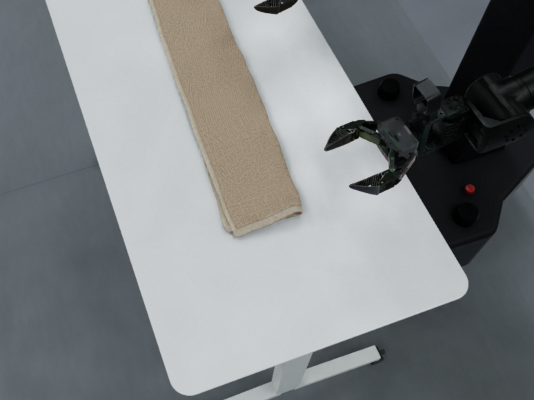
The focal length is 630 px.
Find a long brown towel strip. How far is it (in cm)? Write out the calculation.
Pixel: (218, 83)
Edges: (189, 120), (260, 96)
Apparent span = √((260 − 189)² + (120 − 96)²) = 75 px
True span ≈ 16.7 cm
Depth = focal length × true span / apparent span = 630 × 16.7 / 75 = 140.3 cm
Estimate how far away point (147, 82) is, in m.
1.480
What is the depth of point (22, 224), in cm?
223.7
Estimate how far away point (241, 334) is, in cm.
119.1
